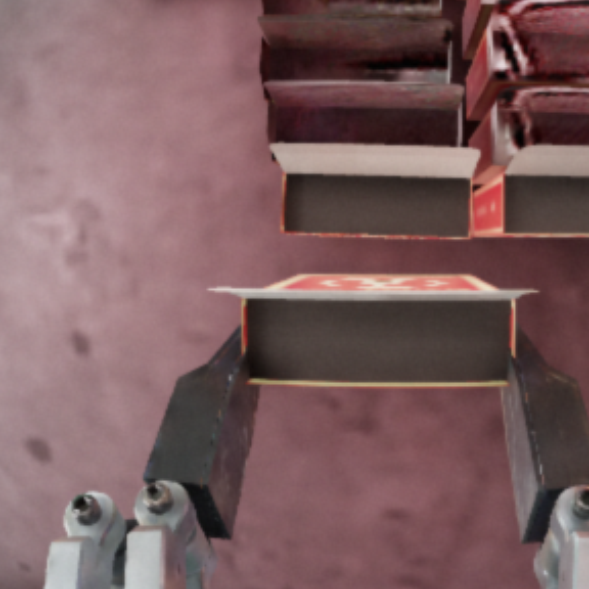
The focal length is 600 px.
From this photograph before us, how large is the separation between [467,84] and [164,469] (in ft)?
0.668

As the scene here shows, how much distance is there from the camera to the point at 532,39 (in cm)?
17.7

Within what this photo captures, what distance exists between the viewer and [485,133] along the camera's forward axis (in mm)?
193

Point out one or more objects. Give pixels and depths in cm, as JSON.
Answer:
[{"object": "open red box", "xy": [446, 342], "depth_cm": 12.6}]

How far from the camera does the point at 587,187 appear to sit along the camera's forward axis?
0.169 metres

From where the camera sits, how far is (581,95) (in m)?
0.160

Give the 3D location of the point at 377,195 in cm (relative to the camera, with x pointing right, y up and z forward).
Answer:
(2.5, 3.0, 18.1)

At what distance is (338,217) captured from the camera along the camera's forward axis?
0.604 ft

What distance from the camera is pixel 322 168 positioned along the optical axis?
0.579ft

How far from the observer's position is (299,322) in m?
0.131

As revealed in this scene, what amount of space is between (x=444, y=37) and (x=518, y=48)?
29mm

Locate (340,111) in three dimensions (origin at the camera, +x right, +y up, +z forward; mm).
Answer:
(14, 60, 191)

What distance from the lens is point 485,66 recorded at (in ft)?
0.602
